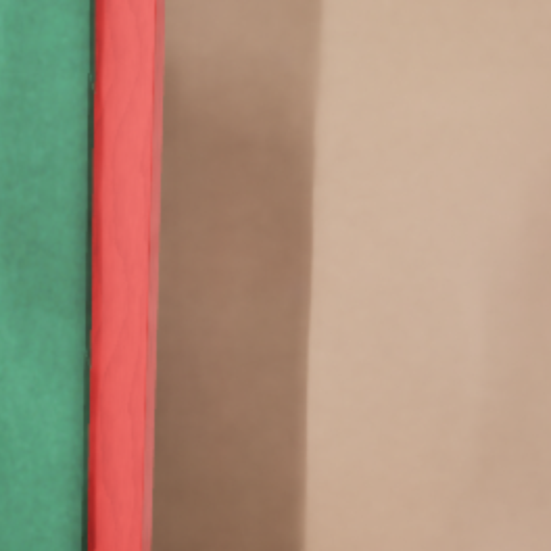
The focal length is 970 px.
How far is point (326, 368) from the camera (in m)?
0.327
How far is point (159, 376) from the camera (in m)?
0.332
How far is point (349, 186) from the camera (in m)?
0.325
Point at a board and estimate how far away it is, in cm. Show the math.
Location: (136, 3)
Edge pixels: (92, 249), (158, 250)
Size in pixels = sqrt((158 - 92)^2 + (250 - 249)^2) = 66 px
Physical size ≈ 1.9 cm
Distance = focal length * physical size / size in pixels = 970 * 1.9 / 66 = 27.9 cm
